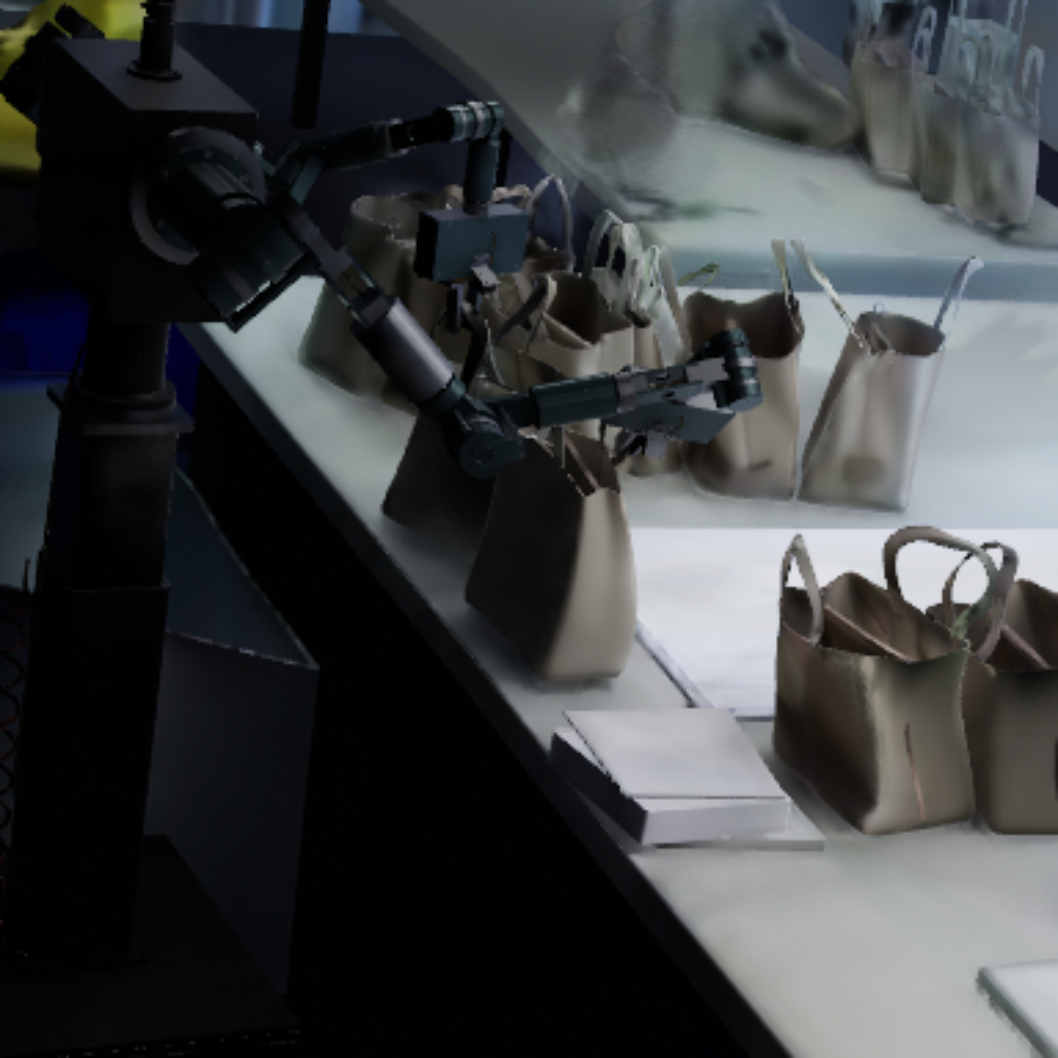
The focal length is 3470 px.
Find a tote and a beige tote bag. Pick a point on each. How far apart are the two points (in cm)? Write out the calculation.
Tote: at (1056, 701), depth ≈ 418.8 cm
Beige tote bag: at (582, 599), depth ≈ 439.8 cm
Gap in the image plane ≈ 59.1 cm
Depth gap = 439.8 - 418.8 = 21.0 cm
Distance = sqrt(gap in the image plane^2 + depth gap^2) = sqrt(59.1^2 + 21.0^2) = 62.7 cm
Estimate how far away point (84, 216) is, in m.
4.21
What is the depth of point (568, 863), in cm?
517.7
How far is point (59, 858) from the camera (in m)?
4.50
